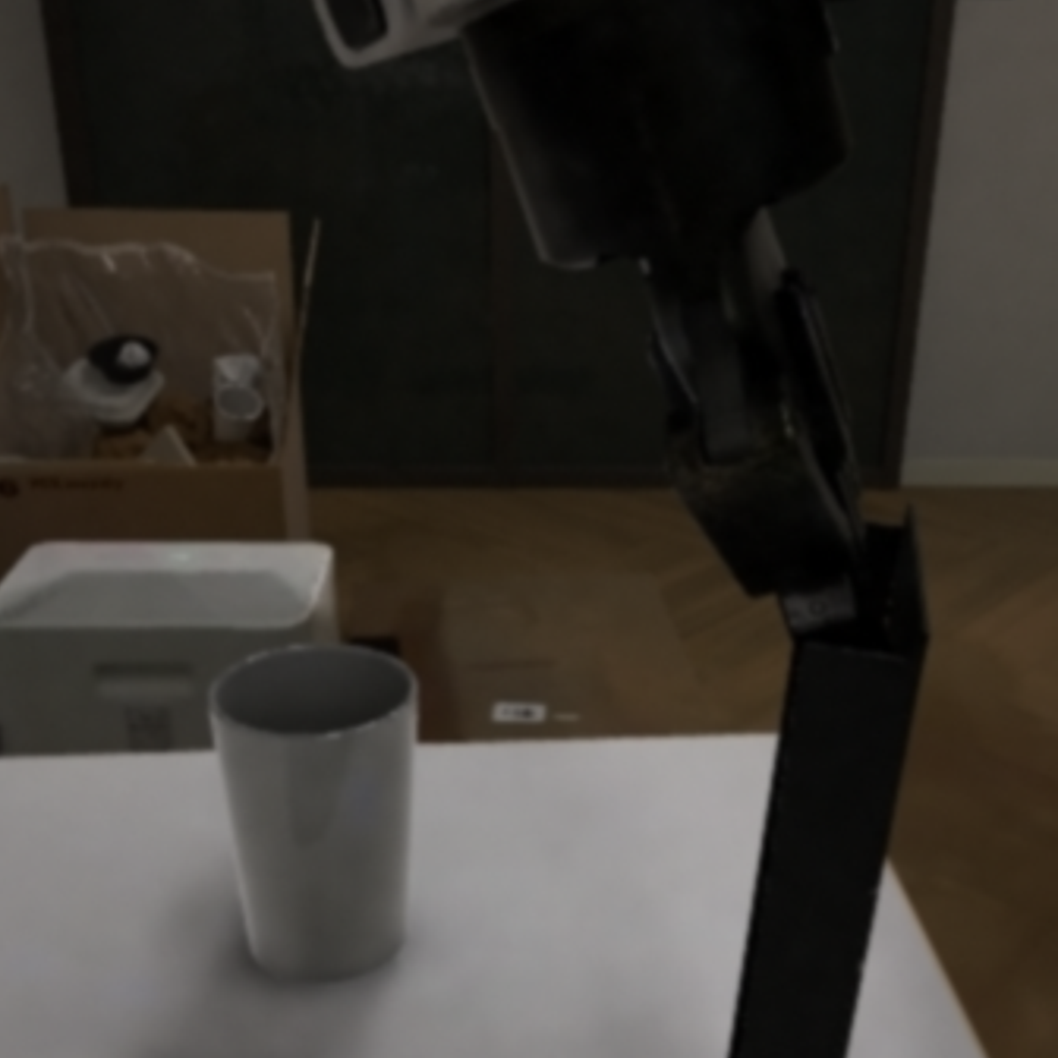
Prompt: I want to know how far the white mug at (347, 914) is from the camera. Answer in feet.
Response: 1.9 feet

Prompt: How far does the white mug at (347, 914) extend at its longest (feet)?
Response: 0.5 feet

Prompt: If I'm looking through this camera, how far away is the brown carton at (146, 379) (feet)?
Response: 6.7 feet

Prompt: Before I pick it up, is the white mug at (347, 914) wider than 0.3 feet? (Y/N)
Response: N

